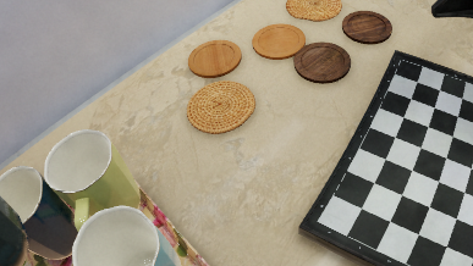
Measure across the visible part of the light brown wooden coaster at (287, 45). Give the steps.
Physical size ≈ 9.1 cm
Edges: (251, 41), (305, 41)
Size in pixels = 305 − 251 = 54 px
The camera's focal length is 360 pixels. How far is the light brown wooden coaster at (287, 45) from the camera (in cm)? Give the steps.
Distance from the camera = focal length × physical size / size in pixels = 360 × 9.1 / 54 = 60.7 cm
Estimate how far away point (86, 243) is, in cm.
29.8
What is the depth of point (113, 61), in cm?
63.4
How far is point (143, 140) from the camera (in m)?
0.51
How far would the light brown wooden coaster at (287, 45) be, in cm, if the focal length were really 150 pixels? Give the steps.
Distance from the camera = focal length × physical size / size in pixels = 150 × 9.1 / 54 = 25.3 cm
